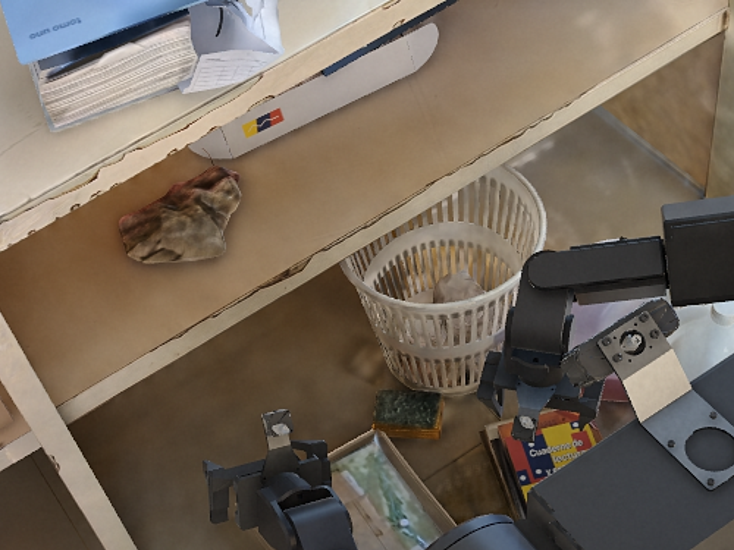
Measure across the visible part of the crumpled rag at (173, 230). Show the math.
Real size ≈ 16.5 cm
Edges: (126, 253), (240, 198)
Apparent size = √((240 − 126)² + (253 − 198)²) = 127 px
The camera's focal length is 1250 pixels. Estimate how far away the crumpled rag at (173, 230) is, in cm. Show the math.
Depth = focal length × real size ÷ apparent size = 1250 × 16.5 ÷ 127 = 162.4 cm
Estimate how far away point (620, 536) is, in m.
0.928
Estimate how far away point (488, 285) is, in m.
1.937
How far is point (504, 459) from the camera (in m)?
1.754
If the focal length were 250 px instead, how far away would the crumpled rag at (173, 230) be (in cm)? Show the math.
Depth = focal length × real size ÷ apparent size = 250 × 16.5 ÷ 127 = 32.5 cm
